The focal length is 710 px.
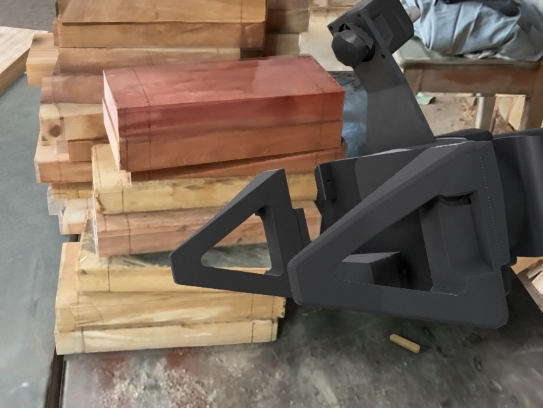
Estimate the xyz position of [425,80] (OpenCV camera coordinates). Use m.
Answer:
(0.429, -0.345, 1.999)

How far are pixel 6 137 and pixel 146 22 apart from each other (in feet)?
1.077

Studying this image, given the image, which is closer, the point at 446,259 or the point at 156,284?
the point at 446,259

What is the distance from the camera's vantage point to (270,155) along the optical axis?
0.564 meters

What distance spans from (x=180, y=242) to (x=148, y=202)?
4.0 centimetres

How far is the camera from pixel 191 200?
565mm

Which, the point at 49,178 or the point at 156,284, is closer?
the point at 156,284

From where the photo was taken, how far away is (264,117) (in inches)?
21.23

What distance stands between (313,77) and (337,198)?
0.719 feet

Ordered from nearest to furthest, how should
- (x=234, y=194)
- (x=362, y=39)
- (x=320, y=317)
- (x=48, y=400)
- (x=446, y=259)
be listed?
(x=446, y=259) < (x=362, y=39) < (x=48, y=400) < (x=234, y=194) < (x=320, y=317)

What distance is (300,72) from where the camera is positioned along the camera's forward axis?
1.884 ft

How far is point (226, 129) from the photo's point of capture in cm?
53.4

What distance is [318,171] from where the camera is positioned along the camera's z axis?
369mm

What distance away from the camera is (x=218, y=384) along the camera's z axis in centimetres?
55.3

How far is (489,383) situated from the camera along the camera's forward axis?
57.7 centimetres

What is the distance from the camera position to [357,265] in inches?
13.20

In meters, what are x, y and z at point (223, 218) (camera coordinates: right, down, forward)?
(-0.023, 0.007, 0.344)

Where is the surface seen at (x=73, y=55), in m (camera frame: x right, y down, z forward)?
(-0.169, -0.127, 0.594)

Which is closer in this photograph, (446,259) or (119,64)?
(446,259)

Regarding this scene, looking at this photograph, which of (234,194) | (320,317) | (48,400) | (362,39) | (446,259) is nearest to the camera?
(446,259)

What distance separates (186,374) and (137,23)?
0.289m

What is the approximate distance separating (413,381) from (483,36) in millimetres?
1617

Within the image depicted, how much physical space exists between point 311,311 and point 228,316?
0.290 feet
